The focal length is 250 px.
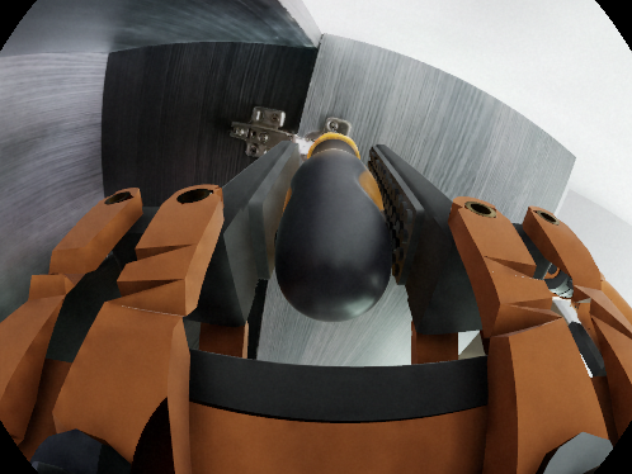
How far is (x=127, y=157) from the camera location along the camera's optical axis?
25.2 centimetres

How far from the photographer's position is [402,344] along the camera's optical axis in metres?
0.306

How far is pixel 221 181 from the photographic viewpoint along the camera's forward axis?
24.3 centimetres

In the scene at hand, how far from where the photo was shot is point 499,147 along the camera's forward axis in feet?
0.592

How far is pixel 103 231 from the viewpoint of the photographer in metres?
0.029

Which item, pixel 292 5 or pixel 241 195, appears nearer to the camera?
pixel 241 195

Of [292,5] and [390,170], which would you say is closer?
[390,170]

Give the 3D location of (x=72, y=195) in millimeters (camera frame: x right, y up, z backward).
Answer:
(-334, 56, -228)

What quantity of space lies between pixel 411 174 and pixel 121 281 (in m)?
0.068

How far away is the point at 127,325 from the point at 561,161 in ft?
1.090

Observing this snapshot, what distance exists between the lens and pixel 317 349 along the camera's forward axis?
1.064 feet

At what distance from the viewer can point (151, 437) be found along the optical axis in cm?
1.1

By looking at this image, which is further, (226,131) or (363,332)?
(363,332)

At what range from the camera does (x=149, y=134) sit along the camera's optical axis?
0.233 metres

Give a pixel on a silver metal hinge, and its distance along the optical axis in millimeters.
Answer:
(265, 132), 197 millimeters

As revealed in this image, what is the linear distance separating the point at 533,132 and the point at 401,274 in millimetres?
248

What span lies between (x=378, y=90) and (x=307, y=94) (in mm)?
58

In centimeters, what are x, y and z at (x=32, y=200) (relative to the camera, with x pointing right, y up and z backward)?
(-34.2, 4.3, -16.1)
